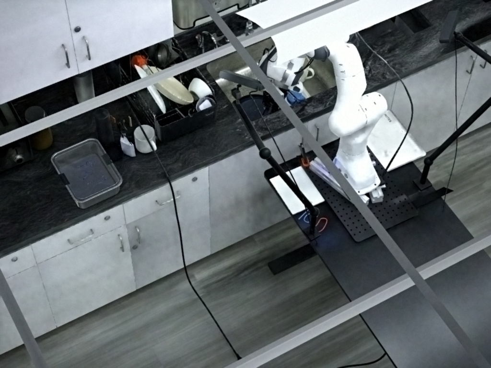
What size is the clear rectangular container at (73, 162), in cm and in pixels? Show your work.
Real span ≈ 26.6 cm
Opposite edges: (72, 145), (104, 200)
Span in pixels = √((104 - 72)² + (200 - 145)²) = 64 px
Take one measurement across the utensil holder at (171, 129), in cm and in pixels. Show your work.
Real span ≈ 26.7 cm
Opposite edges: (156, 130), (217, 105)
Span in pixels = √((217 - 156)² + (130 - 105)²) = 66 px
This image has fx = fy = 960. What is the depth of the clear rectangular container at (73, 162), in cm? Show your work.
Depth = focal length · real span / span in pixels = 960 · 26.6 / 64 = 399.0 cm
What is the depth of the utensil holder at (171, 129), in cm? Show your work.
Depth = focal length · real span / span in pixels = 960 · 26.7 / 66 = 388.4 cm
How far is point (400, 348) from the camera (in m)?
3.618
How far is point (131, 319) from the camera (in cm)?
450.3
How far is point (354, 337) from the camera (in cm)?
446.6
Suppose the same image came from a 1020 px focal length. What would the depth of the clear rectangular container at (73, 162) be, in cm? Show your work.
Depth = focal length · real span / span in pixels = 1020 · 26.6 / 64 = 423.9 cm
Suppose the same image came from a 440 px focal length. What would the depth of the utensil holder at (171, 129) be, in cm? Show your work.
Depth = focal length · real span / span in pixels = 440 · 26.7 / 66 = 178.0 cm
